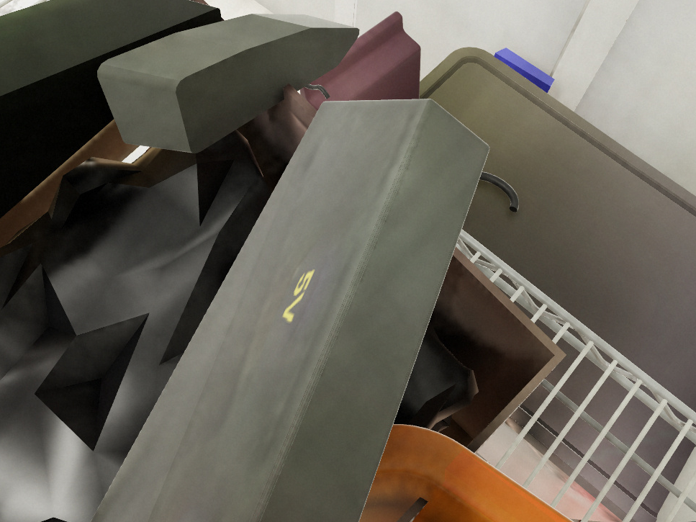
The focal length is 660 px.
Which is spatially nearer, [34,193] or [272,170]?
[272,170]

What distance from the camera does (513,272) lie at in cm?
47.7

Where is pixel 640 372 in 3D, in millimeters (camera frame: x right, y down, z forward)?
(201, 76, 451)

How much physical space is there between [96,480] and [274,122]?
17.7 cm

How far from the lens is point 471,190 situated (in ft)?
0.549

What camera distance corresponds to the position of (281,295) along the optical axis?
17.8 centimetres

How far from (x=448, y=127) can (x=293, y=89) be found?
5.20 inches

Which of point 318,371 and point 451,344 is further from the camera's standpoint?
point 451,344

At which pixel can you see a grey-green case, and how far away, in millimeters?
[235,80], 254 millimeters

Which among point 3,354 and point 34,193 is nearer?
point 3,354

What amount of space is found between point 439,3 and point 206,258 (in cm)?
96.0

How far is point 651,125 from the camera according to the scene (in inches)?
39.71

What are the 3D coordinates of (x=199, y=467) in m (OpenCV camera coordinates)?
(-0.035, 0.049, 0.158)

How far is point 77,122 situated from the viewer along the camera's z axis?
0.852 ft

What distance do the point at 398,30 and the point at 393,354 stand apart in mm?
670

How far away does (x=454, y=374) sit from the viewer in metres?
0.277

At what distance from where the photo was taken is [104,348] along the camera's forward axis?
0.902ft

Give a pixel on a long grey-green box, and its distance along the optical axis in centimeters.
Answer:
[206,456], 15.8 centimeters

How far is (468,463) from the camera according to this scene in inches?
8.21
